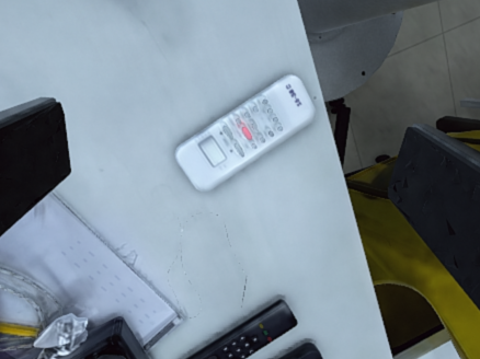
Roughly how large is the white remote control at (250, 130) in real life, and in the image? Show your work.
Actual span: about 13.6 cm
Edge pixels: (185, 174), (307, 93)
Span in the image = sqrt((307 - 185)^2 + (174 - 93)^2) = 146 px
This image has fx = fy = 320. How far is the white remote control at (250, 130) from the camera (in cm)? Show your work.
Distance = focal length * actual span / span in the image = 320 * 13.6 / 146 = 29.8 cm
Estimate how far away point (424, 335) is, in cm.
105.6
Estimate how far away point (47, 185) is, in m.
0.084
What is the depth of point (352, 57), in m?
0.839
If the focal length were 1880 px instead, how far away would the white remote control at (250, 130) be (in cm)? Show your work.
Distance = focal length * actual span / span in the image = 1880 * 13.6 / 146 = 175.1 cm
